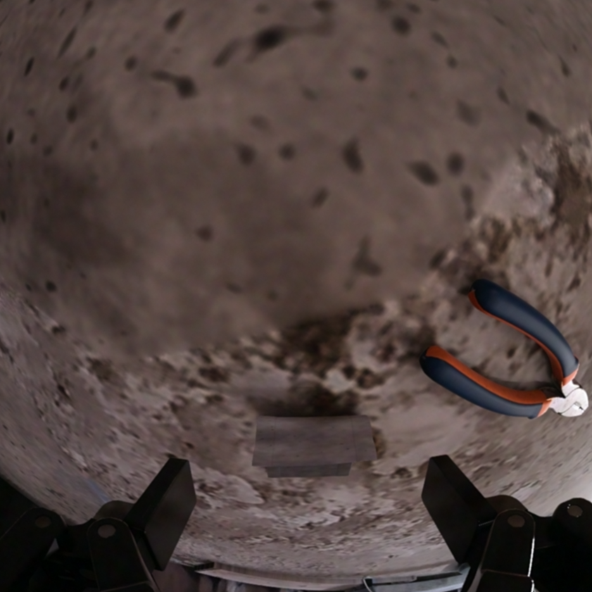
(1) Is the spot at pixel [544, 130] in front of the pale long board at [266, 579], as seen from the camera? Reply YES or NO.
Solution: YES
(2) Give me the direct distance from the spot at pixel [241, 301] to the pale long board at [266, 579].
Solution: 491mm
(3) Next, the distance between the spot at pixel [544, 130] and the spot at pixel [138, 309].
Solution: 204mm
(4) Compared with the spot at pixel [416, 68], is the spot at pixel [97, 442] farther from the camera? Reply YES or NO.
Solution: YES
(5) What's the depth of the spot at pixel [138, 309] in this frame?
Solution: 121mm
